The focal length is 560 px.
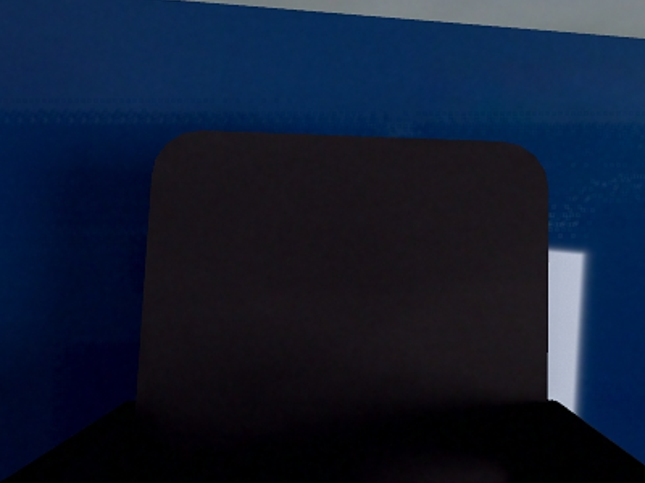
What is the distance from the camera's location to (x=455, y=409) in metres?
0.104

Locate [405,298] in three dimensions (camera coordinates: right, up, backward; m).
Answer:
(0.016, -0.011, -0.106)

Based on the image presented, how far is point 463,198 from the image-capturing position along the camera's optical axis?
106mm

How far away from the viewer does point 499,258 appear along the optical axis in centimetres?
10.5

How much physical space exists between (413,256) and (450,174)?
0.057 ft

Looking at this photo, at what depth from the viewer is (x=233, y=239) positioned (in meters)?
0.108

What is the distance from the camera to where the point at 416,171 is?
10.7cm

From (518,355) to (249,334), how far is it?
50 millimetres

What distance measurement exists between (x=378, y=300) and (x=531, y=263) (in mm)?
30

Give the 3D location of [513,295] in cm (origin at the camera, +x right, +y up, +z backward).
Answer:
(3.6, -1.0, -10.5)

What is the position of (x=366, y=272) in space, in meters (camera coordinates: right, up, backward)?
(0.008, -0.006, -0.106)

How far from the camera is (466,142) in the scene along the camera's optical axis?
0.350 feet

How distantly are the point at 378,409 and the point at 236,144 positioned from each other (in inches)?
2.23

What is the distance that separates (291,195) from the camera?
108mm

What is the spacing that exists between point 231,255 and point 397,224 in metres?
0.032

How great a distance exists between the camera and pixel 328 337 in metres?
0.106

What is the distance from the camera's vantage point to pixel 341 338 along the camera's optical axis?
0.348 feet
